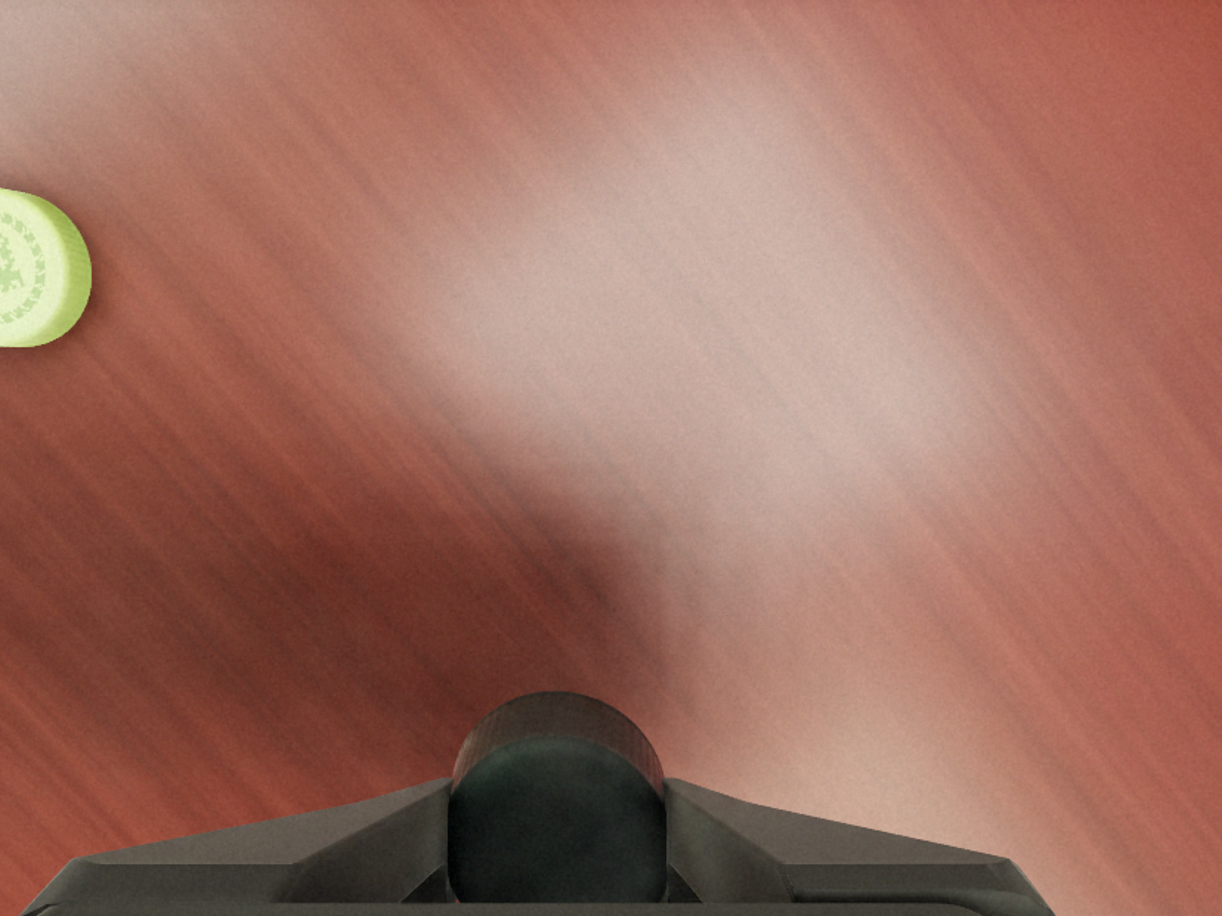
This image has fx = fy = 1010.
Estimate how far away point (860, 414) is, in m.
0.212
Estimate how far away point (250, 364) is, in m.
0.210
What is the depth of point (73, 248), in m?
0.200
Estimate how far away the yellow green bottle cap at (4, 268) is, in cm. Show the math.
Actual size ≈ 3.0 cm
Opposite edges: (4, 189), (4, 345)
Size in the image = 345 − 189 = 156 px
Depth = focal length × actual size ÷ size in the image = 1010 × 3.0 ÷ 156 = 19.4 cm
